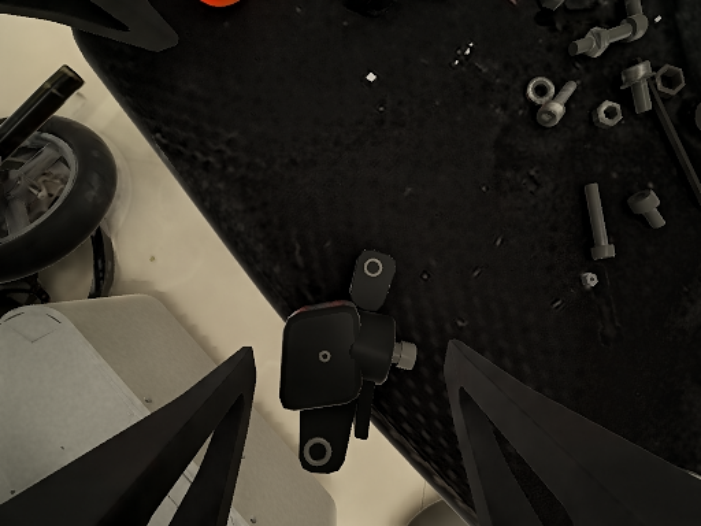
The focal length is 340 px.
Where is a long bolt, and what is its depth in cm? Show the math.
Position in the image: (600, 229)
Endpoints: (589, 185), (604, 258)
Size in the image = sqrt((604 - 589)^2 + (258 - 185)^2) = 75 px
Real size: about 3.3 cm
Distance from the camera = focal length * real size / size in the image = 340 * 3.3 / 75 = 15.0 cm
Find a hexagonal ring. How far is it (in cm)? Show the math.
Position in the image: (666, 92)
Endpoints: (660, 68), (677, 91)
Size in the image = sqrt((677 - 660)^2 + (91 - 68)^2) = 29 px
Real size: about 1.3 cm
Distance from the camera = focal length * real size / size in the image = 340 * 1.3 / 29 = 15.2 cm
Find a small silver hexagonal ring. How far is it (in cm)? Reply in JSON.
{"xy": [611, 106], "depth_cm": 15.1}
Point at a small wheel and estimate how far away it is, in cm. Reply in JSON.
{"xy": [73, 210], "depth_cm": 48.3}
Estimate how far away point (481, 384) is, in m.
0.086
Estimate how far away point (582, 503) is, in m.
0.052
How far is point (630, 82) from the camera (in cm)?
14.7
